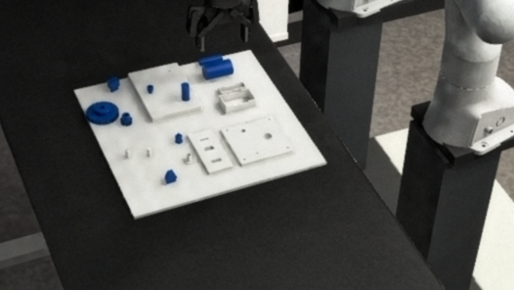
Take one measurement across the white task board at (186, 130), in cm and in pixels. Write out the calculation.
Physical size ≈ 38.2 cm
Edges: (103, 154), (286, 102)
Size in the image = √((286 − 103)² + (154 − 102)²) = 190 px
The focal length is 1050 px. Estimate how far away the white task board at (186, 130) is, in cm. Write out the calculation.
Depth = focal length × physical size ÷ size in the image = 1050 × 38.2 ÷ 190 = 211.1 cm
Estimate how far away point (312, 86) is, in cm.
259.0
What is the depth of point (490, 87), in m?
2.04
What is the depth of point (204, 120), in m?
2.09
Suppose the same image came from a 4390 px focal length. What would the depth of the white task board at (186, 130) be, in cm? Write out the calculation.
Depth = focal length × physical size ÷ size in the image = 4390 × 38.2 ÷ 190 = 882.6 cm
